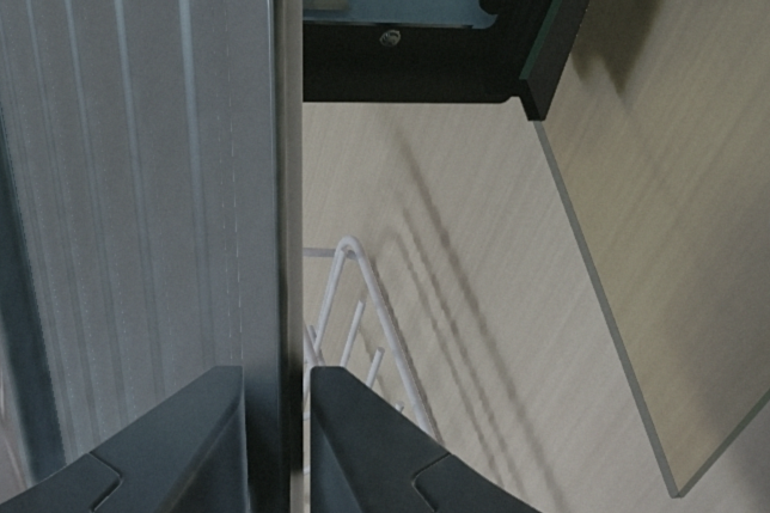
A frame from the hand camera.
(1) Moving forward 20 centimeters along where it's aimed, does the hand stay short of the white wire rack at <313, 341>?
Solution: yes
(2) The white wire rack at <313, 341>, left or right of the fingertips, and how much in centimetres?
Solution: right by 0.4 centimeters
